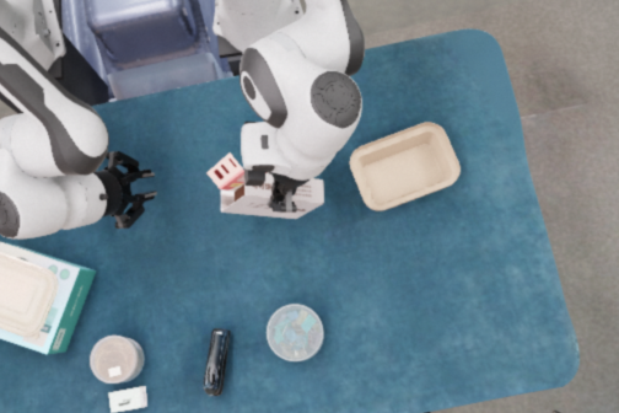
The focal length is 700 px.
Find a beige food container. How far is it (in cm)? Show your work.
Location: (415, 165)
Endpoints: (357, 184), (451, 148)
Apparent span = sqrt((451 - 357)^2 + (184 - 148)^2) = 101 px
Real span ≈ 18.7 cm
Distance from the camera = focal length * real span / apparent span = 700 * 18.7 / 101 = 129.6 cm
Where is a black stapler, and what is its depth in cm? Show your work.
Location: (216, 341)
Endpoints: (212, 395), (220, 328)
Apparent span = sqrt((220 - 212)^2 + (395 - 328)^2) = 67 px
Real span ≈ 12.0 cm
Distance from the camera = focal length * real span / apparent span = 700 * 12.0 / 67 = 125.4 cm
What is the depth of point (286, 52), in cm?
89.0
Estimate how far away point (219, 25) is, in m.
1.431
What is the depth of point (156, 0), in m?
1.437
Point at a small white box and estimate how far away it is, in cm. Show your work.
Location: (139, 400)
Endpoints: (109, 403), (146, 396)
Apparent span = sqrt((146 - 109)^2 + (403 - 396)^2) = 38 px
Real span ≈ 6.8 cm
Distance from the camera = focal length * real span / apparent span = 700 * 6.8 / 38 = 125.3 cm
